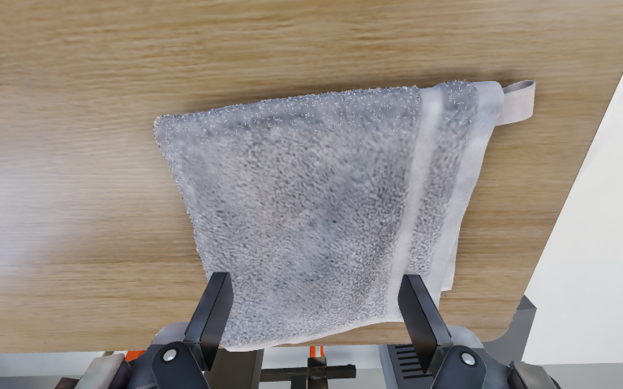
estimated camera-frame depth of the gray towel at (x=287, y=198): 151 mm
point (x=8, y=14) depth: 128 mm
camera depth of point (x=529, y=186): 170 mm
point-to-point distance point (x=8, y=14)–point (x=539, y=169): 306 mm
